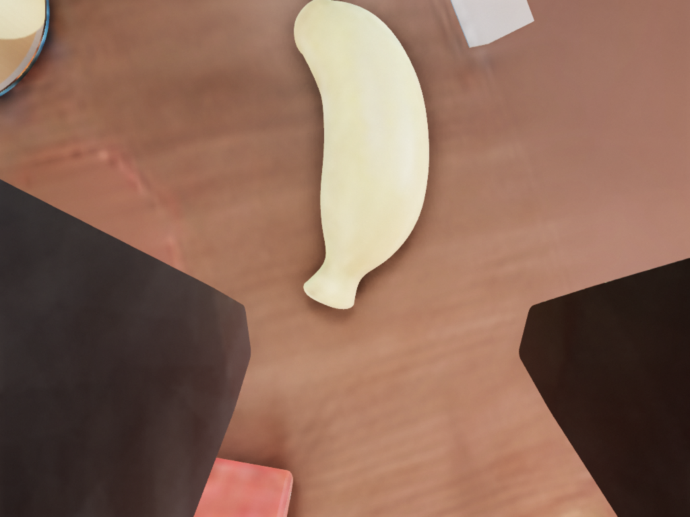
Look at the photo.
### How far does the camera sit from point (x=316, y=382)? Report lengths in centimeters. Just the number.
13.4

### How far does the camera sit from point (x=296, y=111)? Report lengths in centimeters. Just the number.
13.7

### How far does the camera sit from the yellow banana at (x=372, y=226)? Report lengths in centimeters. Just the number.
11.3

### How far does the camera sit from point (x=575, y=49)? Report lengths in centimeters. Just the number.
13.8

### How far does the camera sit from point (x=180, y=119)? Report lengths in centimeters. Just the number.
13.7

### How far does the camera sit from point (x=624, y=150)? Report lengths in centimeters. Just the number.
13.7

